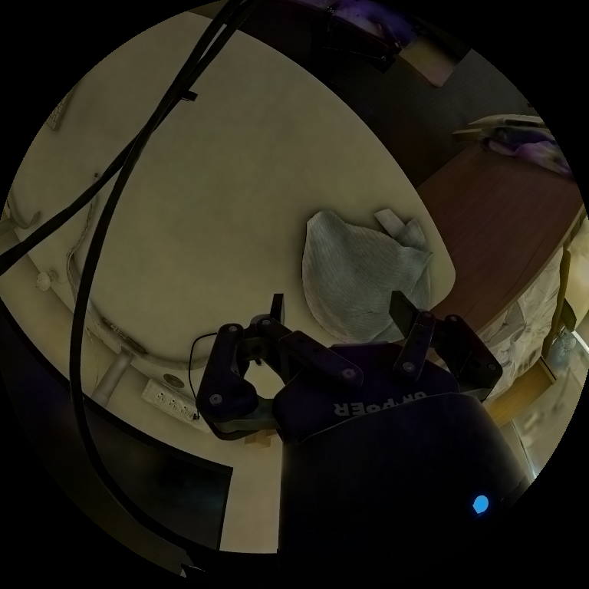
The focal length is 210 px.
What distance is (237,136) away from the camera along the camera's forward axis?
19.2 cm

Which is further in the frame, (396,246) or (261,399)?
(396,246)

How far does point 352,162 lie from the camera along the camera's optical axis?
0.207 metres

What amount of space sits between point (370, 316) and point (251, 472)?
652 millimetres

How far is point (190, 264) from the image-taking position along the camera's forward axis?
0.284 meters

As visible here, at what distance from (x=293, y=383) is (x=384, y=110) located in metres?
1.339

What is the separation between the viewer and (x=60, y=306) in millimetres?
337

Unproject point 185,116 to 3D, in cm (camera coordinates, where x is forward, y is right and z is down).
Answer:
(16.9, -13.8, -22.5)

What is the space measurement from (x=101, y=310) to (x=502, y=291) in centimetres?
86.6

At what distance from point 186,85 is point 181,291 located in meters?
0.308

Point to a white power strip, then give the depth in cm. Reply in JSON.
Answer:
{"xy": [162, 396], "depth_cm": 44.1}

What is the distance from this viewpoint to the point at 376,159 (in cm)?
20.3

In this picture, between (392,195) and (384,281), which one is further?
(384,281)

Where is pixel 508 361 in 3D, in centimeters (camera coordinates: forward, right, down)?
(60.3, 105.2, 33.0)

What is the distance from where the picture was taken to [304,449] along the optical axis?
42mm

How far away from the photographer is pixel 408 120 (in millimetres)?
766

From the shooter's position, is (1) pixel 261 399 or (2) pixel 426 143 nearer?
(1) pixel 261 399

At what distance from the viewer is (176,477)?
213mm
